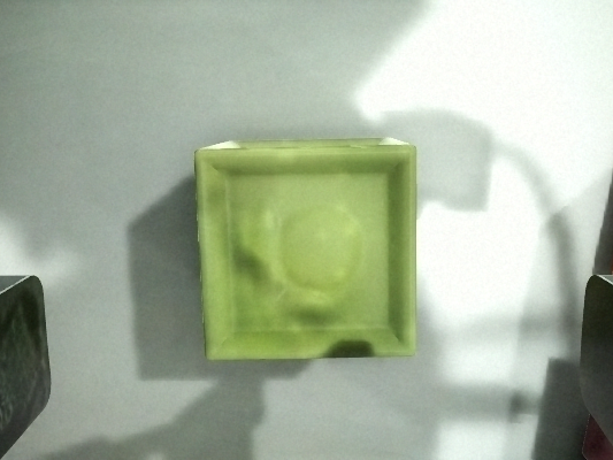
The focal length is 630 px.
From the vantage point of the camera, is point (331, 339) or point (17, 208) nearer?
point (331, 339)

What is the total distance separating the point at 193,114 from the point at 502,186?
10.3 cm

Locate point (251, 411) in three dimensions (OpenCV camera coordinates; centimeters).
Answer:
(-1.9, 6.3, 22.2)

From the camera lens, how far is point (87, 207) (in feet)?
0.690

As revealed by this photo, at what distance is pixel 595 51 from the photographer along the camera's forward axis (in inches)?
7.77

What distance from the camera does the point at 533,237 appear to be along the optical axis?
8.20 inches

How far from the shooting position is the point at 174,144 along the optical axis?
0.206m

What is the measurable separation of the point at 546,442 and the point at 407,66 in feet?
0.455

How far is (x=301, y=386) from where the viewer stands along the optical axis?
0.220 m

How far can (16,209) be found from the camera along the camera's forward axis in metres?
0.211

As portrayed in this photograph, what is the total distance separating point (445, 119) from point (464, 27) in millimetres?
29

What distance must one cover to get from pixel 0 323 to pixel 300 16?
0.142 m

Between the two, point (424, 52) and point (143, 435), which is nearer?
point (424, 52)

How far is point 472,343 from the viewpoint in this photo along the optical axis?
8.47 inches

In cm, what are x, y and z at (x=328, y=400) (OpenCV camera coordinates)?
(0.8, 5.9, 22.0)

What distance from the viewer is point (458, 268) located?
21.1 cm

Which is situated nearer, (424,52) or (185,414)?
(424,52)
